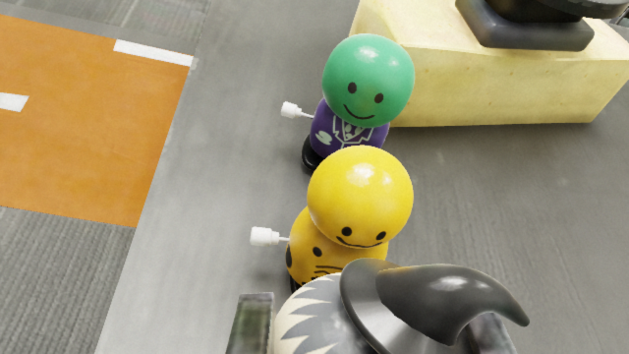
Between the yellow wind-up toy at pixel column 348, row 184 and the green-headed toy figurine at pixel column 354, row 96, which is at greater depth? green-headed toy figurine
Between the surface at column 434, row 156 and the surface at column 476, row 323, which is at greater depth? surface at column 434, row 156
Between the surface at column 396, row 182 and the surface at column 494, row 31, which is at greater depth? surface at column 494, row 31
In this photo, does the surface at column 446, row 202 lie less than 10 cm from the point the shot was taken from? Nope
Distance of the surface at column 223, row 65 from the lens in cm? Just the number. 24
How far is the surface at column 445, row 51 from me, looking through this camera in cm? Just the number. 21
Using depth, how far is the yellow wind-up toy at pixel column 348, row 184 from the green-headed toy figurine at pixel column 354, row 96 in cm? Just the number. 5
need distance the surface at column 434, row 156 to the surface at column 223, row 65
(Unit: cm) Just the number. 11
